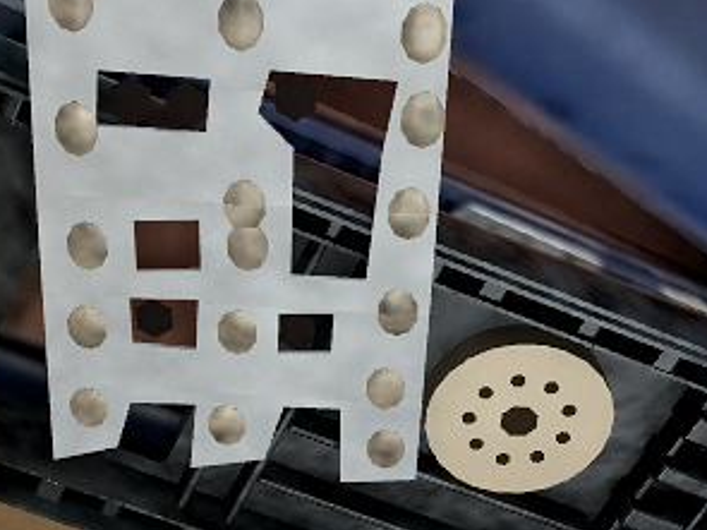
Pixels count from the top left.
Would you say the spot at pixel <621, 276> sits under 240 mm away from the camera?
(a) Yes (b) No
a
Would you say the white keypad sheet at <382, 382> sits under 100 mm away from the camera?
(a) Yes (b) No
b
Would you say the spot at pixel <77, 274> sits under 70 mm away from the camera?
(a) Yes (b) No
b
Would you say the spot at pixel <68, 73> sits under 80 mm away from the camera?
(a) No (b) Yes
a
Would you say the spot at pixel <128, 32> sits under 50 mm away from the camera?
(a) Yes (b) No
b
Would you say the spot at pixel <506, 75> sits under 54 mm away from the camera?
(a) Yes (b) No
b
